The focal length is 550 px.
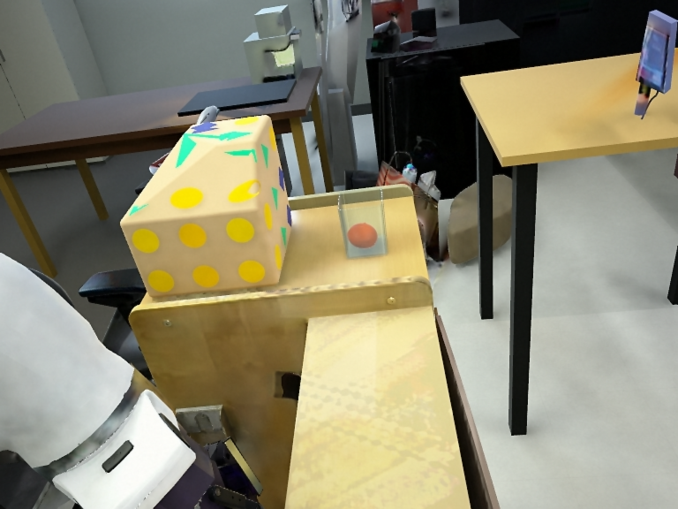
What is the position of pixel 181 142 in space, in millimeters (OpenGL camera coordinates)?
(-211, 150, -732)

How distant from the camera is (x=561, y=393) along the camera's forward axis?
1.776 m

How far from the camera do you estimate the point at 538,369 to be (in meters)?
1.878

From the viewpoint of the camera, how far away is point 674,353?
185.1 centimetres

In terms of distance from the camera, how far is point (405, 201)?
34.42 inches

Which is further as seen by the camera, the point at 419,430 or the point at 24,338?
the point at 419,430

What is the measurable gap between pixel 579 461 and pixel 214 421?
48.00 inches

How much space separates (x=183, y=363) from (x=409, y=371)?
321mm

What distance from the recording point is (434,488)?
456 millimetres

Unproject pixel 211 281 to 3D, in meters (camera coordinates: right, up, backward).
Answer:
(-0.166, -0.035, -0.710)

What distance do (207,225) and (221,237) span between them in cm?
2.2

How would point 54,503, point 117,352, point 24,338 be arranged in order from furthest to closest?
point 117,352 → point 54,503 → point 24,338

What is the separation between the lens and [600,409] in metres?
1.699

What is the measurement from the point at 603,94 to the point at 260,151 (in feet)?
3.595

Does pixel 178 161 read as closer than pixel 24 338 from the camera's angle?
No

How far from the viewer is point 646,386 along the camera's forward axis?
5.736 feet

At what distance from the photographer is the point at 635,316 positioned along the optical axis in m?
2.031

